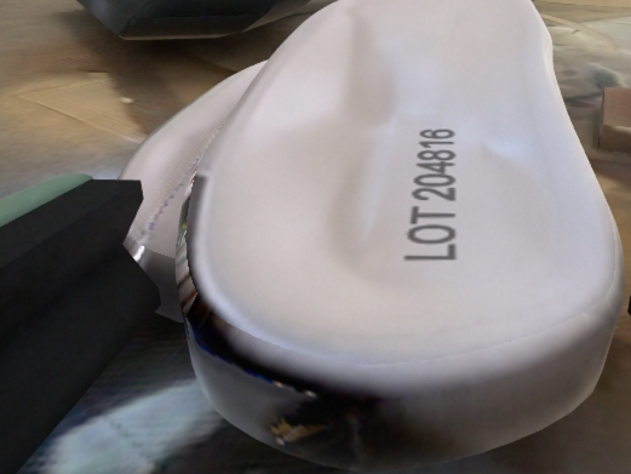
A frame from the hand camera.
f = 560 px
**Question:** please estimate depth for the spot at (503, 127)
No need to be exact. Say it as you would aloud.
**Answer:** Thirteen centimetres

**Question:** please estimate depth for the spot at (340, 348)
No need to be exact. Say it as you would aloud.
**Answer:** Seven centimetres

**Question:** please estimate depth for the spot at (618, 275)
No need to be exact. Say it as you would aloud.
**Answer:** Eight centimetres

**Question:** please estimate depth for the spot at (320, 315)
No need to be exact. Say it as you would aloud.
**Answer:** Seven centimetres

